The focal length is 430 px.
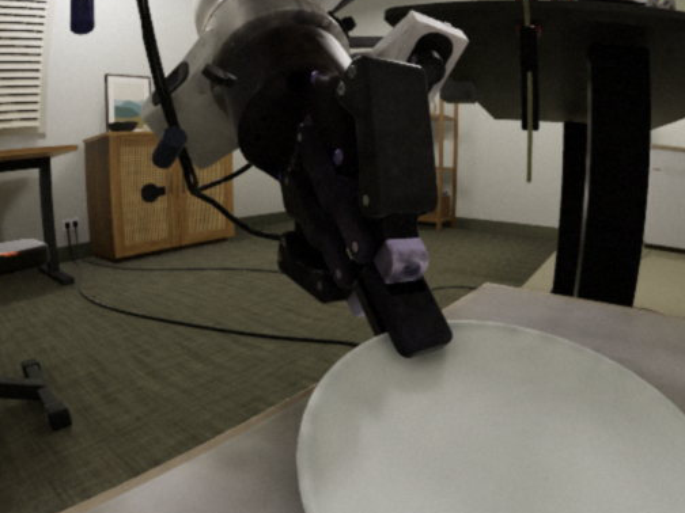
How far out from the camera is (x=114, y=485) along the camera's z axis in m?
0.64

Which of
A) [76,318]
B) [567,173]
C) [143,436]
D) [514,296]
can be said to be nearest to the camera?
[514,296]

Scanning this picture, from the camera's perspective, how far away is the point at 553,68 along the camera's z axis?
0.62m

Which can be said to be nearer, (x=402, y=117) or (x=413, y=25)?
(x=402, y=117)

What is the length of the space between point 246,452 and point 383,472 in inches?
2.44

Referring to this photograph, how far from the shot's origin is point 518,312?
286 millimetres

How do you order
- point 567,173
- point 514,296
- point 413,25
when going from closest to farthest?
1. point 413,25
2. point 514,296
3. point 567,173

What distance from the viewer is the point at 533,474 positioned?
105 mm

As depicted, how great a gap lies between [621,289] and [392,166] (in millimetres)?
488

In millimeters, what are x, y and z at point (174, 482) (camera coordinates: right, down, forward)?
(-56, 74, 121)

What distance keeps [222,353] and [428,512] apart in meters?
1.24

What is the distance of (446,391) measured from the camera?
136mm

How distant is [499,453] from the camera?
11.2 centimetres

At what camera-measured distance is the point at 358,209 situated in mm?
161

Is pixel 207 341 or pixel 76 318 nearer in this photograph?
pixel 207 341

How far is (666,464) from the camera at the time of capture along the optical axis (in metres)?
0.10

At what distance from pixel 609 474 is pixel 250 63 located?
22.8cm

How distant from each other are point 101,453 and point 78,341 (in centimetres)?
70.5

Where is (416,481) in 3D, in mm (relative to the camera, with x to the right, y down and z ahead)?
(19, 59, 101)

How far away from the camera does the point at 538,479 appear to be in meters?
0.10

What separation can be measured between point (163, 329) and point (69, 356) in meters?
0.36

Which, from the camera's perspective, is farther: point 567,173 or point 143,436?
point 567,173

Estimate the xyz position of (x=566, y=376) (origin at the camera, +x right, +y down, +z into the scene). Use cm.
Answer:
(8.6, 4.6, 14.5)
